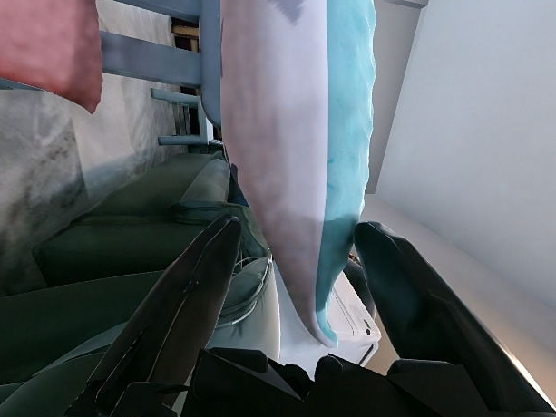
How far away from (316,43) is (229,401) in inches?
4.14

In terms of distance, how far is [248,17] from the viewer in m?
0.088

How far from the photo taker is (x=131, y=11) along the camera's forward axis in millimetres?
947

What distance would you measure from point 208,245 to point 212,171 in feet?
3.205

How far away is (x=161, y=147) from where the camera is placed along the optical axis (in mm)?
1310

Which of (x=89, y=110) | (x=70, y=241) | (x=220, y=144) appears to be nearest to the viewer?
(x=89, y=110)

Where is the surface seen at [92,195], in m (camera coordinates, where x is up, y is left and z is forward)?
(0.047, 0.654, 0.705)

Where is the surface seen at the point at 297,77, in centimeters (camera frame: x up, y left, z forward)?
(5.3, -0.8, 7.9)

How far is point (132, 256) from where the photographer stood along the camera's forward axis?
1.569 ft

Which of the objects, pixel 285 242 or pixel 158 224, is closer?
pixel 285 242

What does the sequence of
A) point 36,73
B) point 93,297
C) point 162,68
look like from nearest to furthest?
point 36,73 → point 162,68 → point 93,297

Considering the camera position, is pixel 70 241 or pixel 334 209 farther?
pixel 70 241

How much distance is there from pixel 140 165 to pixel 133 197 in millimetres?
416

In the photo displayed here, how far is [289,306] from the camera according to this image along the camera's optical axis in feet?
1.988

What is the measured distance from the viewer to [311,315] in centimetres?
7.4

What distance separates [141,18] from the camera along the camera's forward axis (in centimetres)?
104.1

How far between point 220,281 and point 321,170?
5.5cm

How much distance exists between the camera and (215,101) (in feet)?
1.002

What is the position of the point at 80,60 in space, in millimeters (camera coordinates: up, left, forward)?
(147, 195, 196)

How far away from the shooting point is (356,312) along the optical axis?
22.40 inches

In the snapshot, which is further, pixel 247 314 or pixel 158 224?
pixel 158 224

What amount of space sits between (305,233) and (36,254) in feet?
2.339

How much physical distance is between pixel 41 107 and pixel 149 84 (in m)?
0.758
